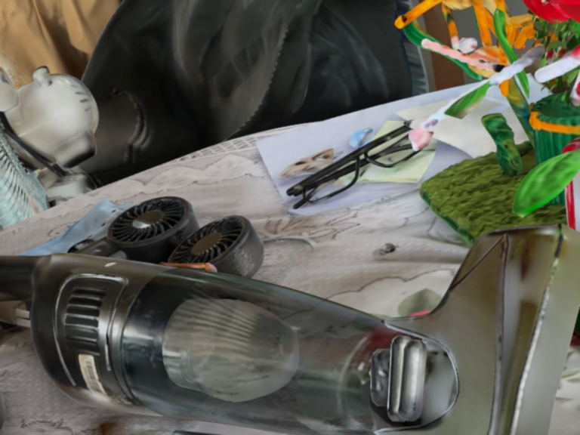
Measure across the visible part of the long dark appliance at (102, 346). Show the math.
Physical size ≈ 11.2 cm
Edge pixels: (98, 408), (109, 257)
Size in pixels = sqrt((109 - 98)^2 + (408 - 257)^2) = 151 px
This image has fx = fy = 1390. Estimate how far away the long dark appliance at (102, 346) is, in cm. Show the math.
Depth = focal length * physical size / size in pixels = 1390 * 11.2 / 151 = 103.1 cm
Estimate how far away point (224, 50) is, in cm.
189.4
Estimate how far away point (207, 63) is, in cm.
196.3
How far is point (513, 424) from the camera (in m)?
0.790
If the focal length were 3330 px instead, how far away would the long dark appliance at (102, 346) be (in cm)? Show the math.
Depth = focal length * physical size / size in pixels = 3330 * 11.2 / 151 = 247.0 cm
